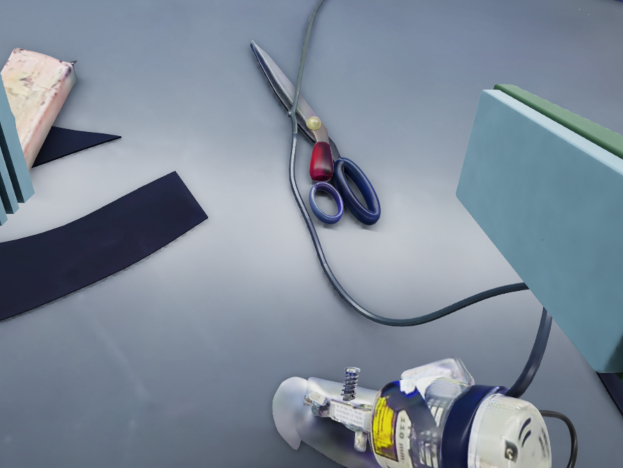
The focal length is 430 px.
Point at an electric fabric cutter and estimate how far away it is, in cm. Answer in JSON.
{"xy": [402, 413], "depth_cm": 29.7}
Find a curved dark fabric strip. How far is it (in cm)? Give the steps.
Pixel: (88, 241)
Endpoints: (59, 227), (82, 288)
Apparent size = √((82 − 59)² + (288 − 227)²) = 65 px
Actual size ≈ 6.6 cm
Distance from the camera = focal length × actual size ÷ apparent size = 430 × 6.6 ÷ 65 = 43.7 cm
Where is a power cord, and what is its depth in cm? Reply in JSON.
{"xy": [354, 305], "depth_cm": 45.1}
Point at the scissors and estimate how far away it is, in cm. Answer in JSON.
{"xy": [325, 157], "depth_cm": 50.5}
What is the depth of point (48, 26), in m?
0.504
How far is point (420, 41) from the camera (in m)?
0.655
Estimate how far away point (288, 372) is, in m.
0.422
